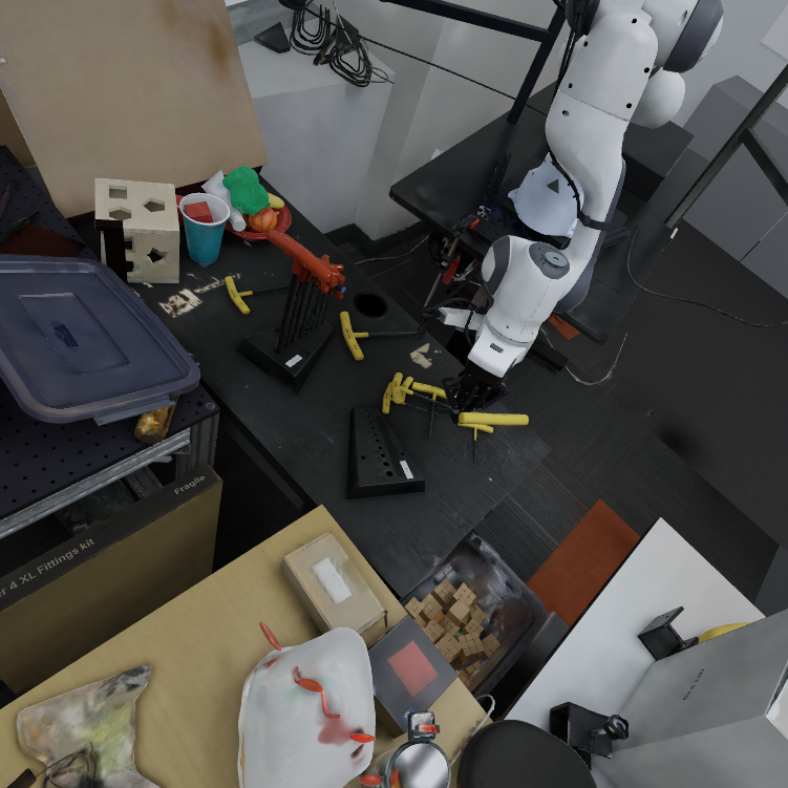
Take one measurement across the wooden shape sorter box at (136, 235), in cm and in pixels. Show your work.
Physical size ≈ 19.4 cm
Edge pixels: (136, 181), (136, 282)
Size in pixels = 282 − 181 = 101 px
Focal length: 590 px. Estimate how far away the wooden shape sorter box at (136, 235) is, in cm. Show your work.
Distance = focal length × physical size ÷ size in pixels = 590 × 19.4 ÷ 101 = 113.3 cm
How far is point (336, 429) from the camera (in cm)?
115.5
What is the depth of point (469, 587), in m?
1.758
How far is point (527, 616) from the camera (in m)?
1.626
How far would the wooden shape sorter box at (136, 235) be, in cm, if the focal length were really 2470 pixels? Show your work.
Distance = focal length × physical size ÷ size in pixels = 2470 × 19.4 ÷ 101 = 474.4 cm
